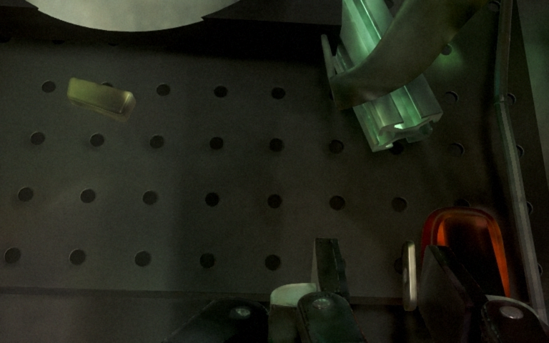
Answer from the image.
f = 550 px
What's the depth of the spot at (502, 272) in this frame, in centimetres? ~20.2 cm
Which object lies further away from the lens, the curved band at (375, 79) or the spot at (541, 81)? the spot at (541, 81)
Tell me the distance from the viewpoint to the spot at (286, 23). In centimetres, please. ~20.8 cm
Estimate how far from the lens the spot at (67, 291) is. In centimetres, please. ~21.5 cm
